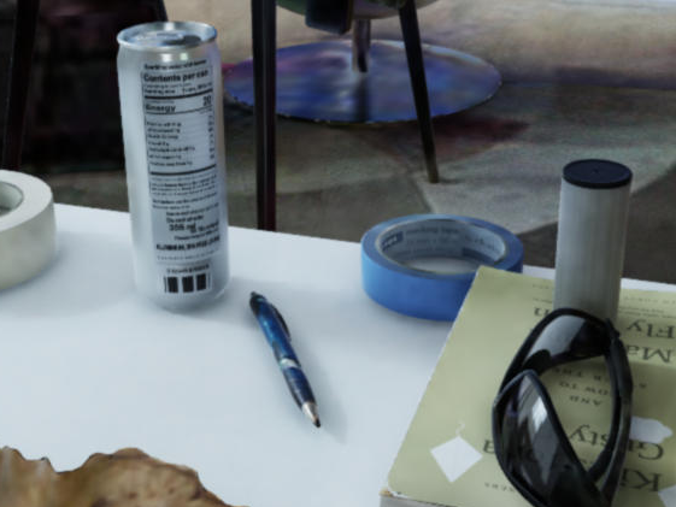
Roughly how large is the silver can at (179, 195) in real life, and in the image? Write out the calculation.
Actual size ≈ 16.2 cm
Edge pixels: (165, 21), (189, 306)
Size in pixels = √((189 - 165)² + (306 - 21)²) = 286 px
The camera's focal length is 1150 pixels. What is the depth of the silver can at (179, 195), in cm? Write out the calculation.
Depth = focal length · actual size / size in pixels = 1150 · 16.2 / 286 = 65.1 cm
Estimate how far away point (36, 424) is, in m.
0.564
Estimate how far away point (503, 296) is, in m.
0.593
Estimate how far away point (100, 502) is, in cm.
43.4
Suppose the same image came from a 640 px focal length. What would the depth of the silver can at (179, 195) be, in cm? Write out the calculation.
Depth = focal length · actual size / size in pixels = 640 · 16.2 / 286 = 36.3 cm
